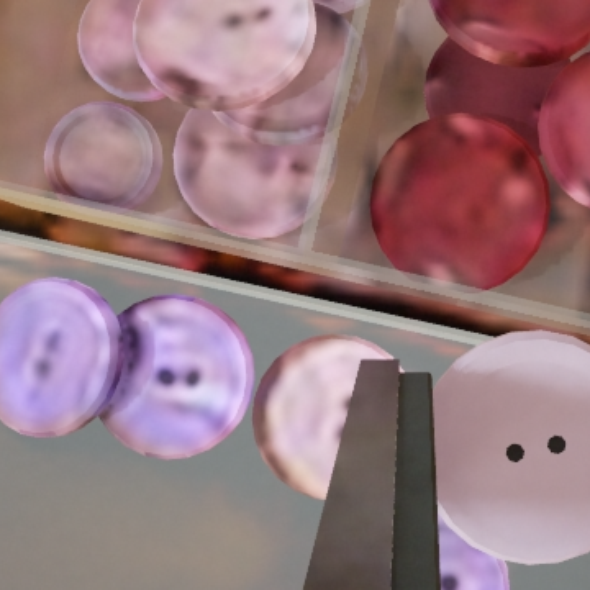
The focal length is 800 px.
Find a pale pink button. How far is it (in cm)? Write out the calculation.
Location: (533, 418)
Endpoints: (532, 331), (541, 563)
Size in pixels = sqrt((541 - 532)^2 + (563 - 331)^2) = 232 px
Physical size: about 2.2 cm
Distance = focal length * physical size / size in pixels = 800 * 2.2 / 232 = 7.6 cm
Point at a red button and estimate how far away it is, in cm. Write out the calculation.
Location: (471, 222)
Endpoints: (373, 178), (548, 217)
Size in pixels = sqrt((548 - 373)^2 + (217 - 178)^2) = 179 px
Physical size: about 2.5 cm
Distance = focal length * physical size / size in pixels = 800 * 2.5 / 179 = 11.2 cm
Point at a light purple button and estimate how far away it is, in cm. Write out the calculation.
Location: (186, 344)
Endpoints: (165, 458), (195, 296)
Size in pixels = sqrt((195 - 165)^2 + (458 - 296)^2) = 165 px
Physical size: about 2.3 cm
Distance = focal length * physical size / size in pixels = 800 * 2.3 / 165 = 11.2 cm
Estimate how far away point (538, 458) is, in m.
0.076
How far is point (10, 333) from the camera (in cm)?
11.5
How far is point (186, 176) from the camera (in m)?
0.115
